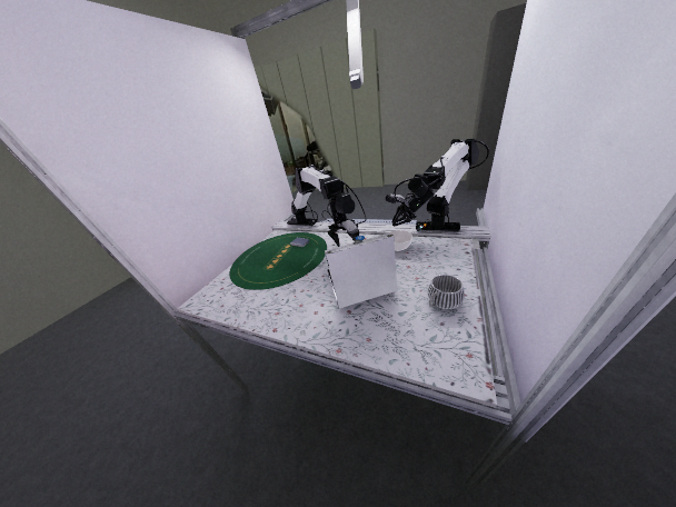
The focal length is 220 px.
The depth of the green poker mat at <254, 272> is 102 centimetres.
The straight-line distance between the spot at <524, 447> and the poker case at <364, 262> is 112 centimetres.
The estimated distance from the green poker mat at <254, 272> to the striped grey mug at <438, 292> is 80 centimetres.
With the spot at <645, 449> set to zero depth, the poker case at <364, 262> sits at -17 centimetres.
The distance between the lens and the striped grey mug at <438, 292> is 63 centimetres.
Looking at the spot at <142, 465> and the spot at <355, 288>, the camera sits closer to the spot at <355, 288>.
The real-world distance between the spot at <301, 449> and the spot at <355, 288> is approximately 95 centimetres.
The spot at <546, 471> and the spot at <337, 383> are 96 centimetres apart.
